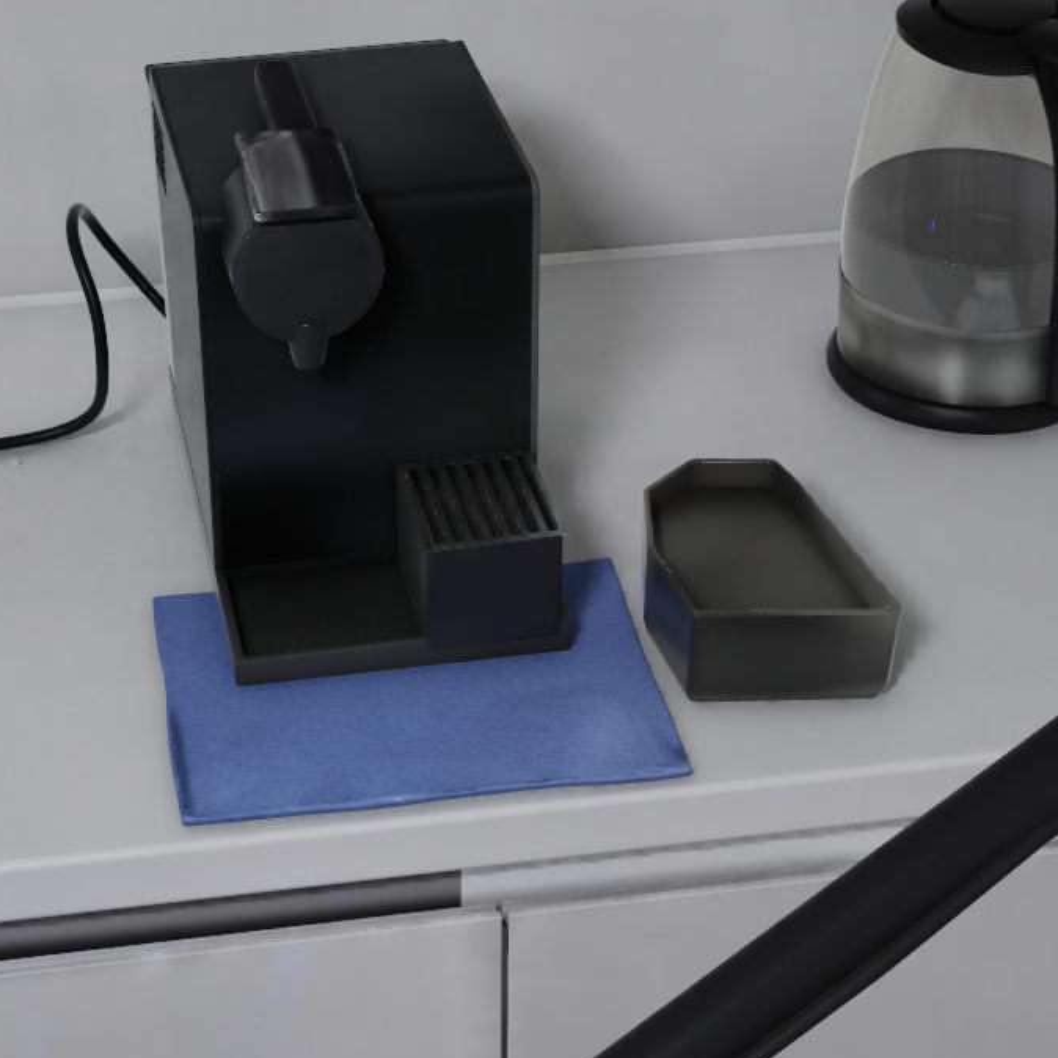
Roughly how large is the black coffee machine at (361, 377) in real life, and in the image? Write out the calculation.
Real size ≈ 34.8 cm
Edge pixels: (335, 48), (385, 669)
Size in pixels = sqrt((385 - 335)^2 + (669 - 48)^2) = 623 px
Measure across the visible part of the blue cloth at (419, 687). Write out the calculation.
Real size ≈ 25.0 cm
Edge pixels: (166, 711), (649, 667)
Size in pixels = sqrt((649 - 166)^2 + (711 - 667)^2) = 485 px
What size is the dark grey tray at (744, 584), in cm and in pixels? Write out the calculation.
Real size ≈ 12.6 cm
Edge pixels: (642, 580), (880, 580)
Size in pixels = 880 - 642 = 238 px
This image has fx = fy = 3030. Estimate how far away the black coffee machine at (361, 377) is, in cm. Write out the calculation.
Depth = focal length * real size / size in pixels = 3030 * 34.8 / 623 = 169.3 cm
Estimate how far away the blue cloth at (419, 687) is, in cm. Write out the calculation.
Depth = focal length * real size / size in pixels = 3030 * 25.0 / 485 = 156.2 cm
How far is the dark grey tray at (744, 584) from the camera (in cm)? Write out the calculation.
Depth = focal length * real size / size in pixels = 3030 * 12.6 / 238 = 160.4 cm
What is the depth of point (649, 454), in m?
1.771
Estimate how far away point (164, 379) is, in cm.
184.2
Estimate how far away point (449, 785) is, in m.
1.486
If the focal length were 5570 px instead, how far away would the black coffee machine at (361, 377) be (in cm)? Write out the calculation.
Depth = focal length * real size / size in pixels = 5570 * 34.8 / 623 = 311.1 cm
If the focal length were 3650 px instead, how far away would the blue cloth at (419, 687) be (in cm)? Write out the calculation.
Depth = focal length * real size / size in pixels = 3650 * 25.0 / 485 = 188.1 cm
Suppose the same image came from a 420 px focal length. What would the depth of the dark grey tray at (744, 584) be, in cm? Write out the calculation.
Depth = focal length * real size / size in pixels = 420 * 12.6 / 238 = 22.2 cm
